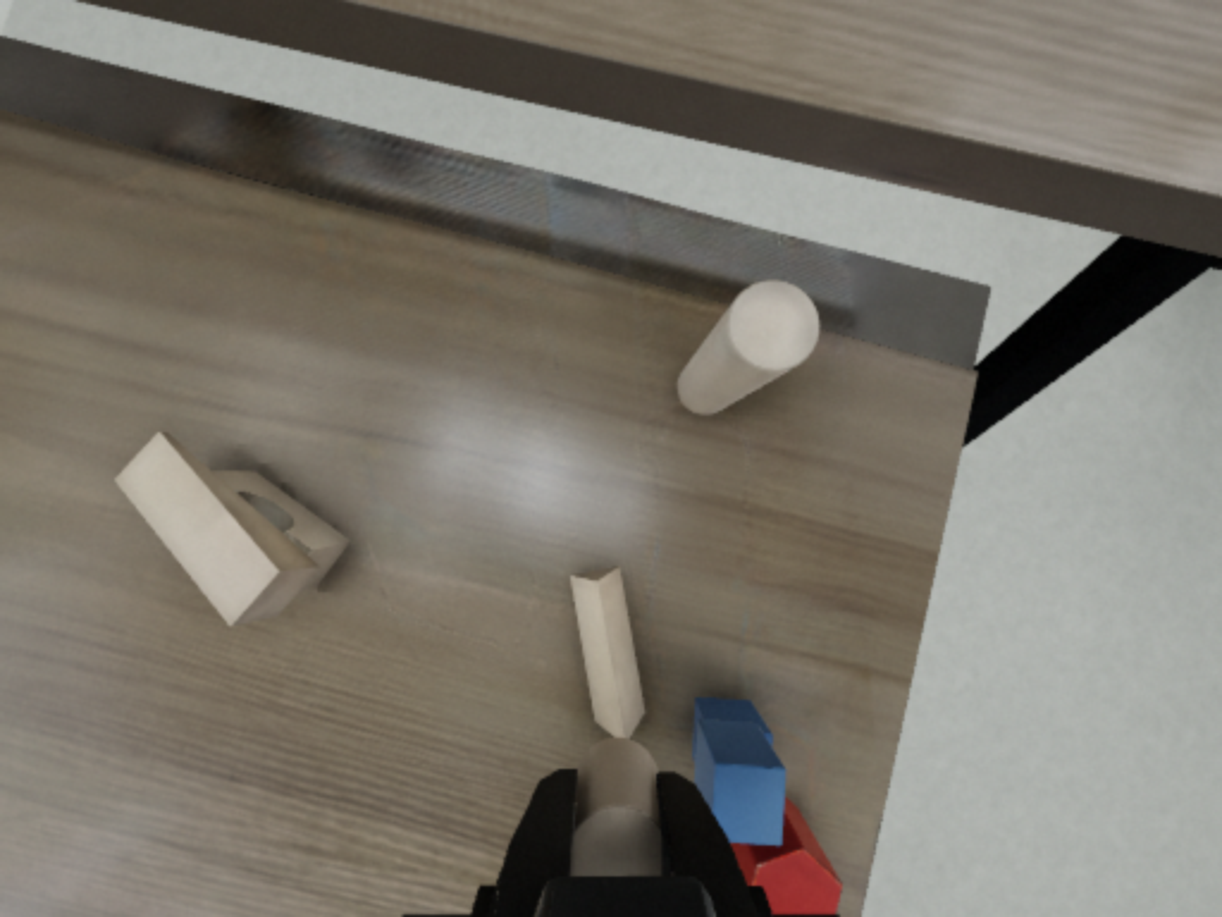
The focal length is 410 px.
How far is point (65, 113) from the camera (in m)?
0.225
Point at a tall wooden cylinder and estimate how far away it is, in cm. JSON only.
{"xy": [738, 357], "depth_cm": 13.1}
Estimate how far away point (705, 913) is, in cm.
6.6
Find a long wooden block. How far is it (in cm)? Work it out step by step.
Location: (232, 557)
Edges: (129, 464), (286, 605)
Span in pixels = √((286 - 129)² + (605 - 464)²) = 211 px
True span ≈ 9.5 cm
Distance from the camera = focal length × true span / span in pixels = 410 × 9.5 / 211 = 18.5 cm
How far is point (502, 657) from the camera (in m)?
0.213
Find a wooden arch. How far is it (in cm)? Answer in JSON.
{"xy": [323, 536], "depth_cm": 20.1}
